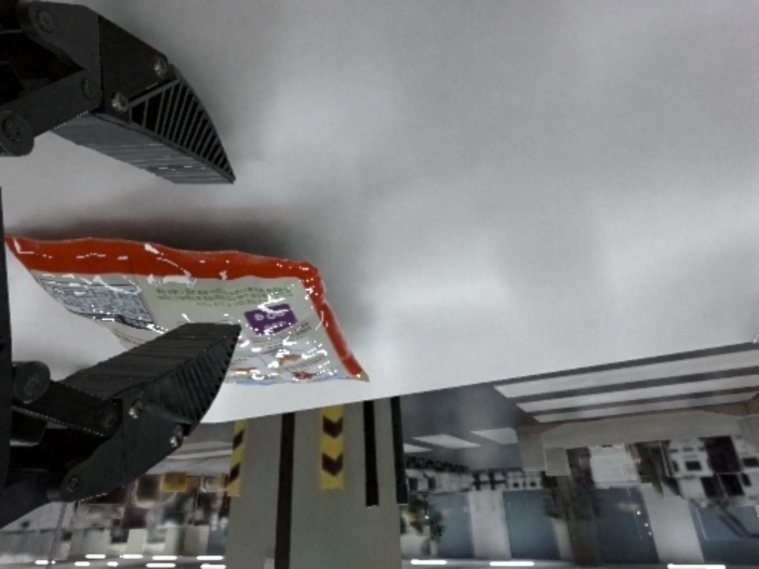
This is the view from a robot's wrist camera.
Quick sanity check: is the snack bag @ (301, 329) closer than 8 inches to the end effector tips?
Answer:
yes
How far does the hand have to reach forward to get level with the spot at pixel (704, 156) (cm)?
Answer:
3.5 centimeters
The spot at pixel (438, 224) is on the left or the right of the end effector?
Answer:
right
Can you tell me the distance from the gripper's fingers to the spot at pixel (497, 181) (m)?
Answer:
0.134 meters
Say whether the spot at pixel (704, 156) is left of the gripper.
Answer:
no
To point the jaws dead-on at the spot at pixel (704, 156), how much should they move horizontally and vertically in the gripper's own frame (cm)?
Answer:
right by 21.8 centimeters / up by 4.5 centimeters
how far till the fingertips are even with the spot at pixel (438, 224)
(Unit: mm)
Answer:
62 millimeters
